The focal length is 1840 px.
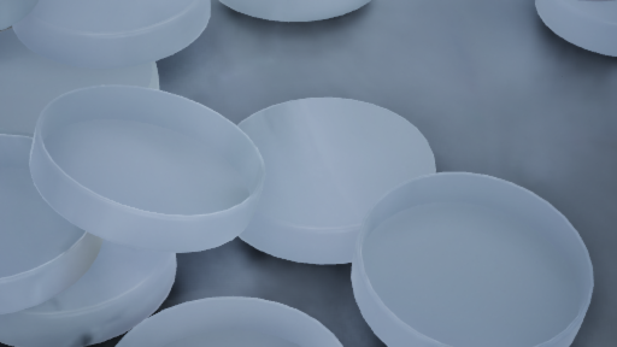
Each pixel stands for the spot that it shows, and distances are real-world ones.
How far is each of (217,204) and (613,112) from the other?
0.113m

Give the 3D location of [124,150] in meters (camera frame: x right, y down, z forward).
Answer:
(-0.042, -0.005, 0.422)

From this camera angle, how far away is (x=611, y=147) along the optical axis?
45.4cm

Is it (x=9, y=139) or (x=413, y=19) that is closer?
(x=9, y=139)

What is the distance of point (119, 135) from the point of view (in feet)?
1.398

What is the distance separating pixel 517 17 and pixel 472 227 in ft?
0.333

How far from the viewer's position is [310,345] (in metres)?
0.394

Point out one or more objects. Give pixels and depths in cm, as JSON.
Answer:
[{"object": "round lid", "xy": [199, 189], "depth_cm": 41.6}]

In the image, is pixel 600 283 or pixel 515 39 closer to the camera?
pixel 600 283

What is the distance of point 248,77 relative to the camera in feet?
1.566

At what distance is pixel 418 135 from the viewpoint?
1.444 ft

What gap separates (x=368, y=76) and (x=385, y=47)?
14mm

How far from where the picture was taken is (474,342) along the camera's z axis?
1.290 ft

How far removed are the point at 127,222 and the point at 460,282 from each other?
0.245ft

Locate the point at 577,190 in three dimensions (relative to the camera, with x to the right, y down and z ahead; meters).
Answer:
(0.064, 0.004, 0.441)

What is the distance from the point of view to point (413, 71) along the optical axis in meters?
0.479

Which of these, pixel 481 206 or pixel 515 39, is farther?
pixel 515 39

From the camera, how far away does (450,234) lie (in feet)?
1.357
